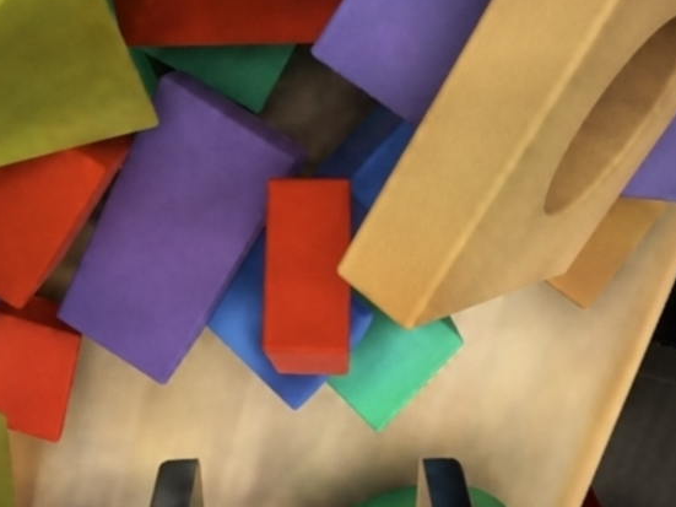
[request] Guess how far pixel <46, 282> is from the lens. (Unit: millimeters) Digits only.
[reply] 249
[request] What's the depth of the natural wood coloured block near <598, 36> in this frame? (Unit: millimeters) Digits only.
[reply] 107
[request] Tell me the distance from the viewpoint to pixel <74, 357>. (Unit: millimeters) Digits only.
[reply] 236
[request] Tell me how far into the scene pixel <155, 42> sits, measured from the camera. (Unit: millimeters) Digits only.
[reply] 166
[request] Of pixel <174, 324> and pixel <544, 70>, which has the smaller depth?
[reply] pixel <544, 70>
[request] how far pixel <174, 324> from the natural wood coloured block near <598, 36>
(Unit: millimeters) Digits only.
[reply] 139
